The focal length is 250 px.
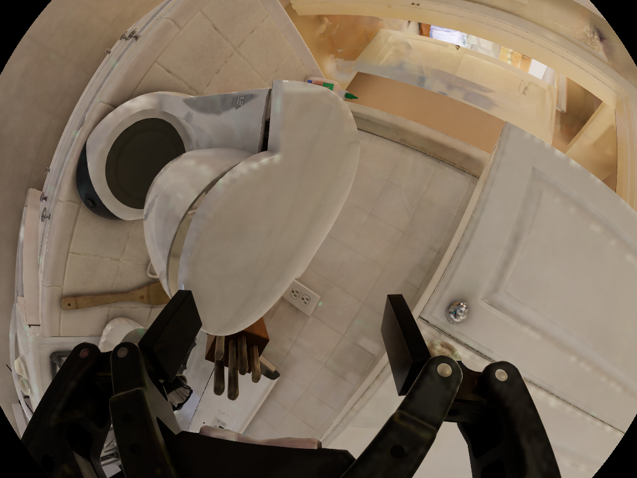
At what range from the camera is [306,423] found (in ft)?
2.12

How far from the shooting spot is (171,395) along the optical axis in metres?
0.55

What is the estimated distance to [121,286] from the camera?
0.38m

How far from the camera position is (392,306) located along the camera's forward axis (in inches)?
3.60

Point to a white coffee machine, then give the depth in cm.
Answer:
(136, 169), 28.6 cm

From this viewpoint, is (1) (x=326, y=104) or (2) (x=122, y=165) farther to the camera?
(2) (x=122, y=165)

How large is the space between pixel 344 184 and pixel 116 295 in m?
0.47

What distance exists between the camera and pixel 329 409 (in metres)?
0.63

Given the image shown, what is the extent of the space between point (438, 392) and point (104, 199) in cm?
40.7

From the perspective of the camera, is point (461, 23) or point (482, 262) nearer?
point (482, 262)

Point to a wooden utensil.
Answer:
(149, 296)

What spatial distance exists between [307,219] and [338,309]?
0.53m

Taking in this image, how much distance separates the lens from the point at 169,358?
0.249 feet

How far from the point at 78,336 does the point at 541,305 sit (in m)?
0.84

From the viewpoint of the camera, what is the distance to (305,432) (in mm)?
640

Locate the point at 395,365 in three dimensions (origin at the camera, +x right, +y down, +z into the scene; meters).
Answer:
(0.029, 0.047, 0.081)

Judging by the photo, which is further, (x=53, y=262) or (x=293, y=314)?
(x=293, y=314)

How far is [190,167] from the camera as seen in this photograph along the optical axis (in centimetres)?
15.1

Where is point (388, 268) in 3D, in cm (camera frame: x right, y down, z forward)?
(19.0, 8.0, 65.0)
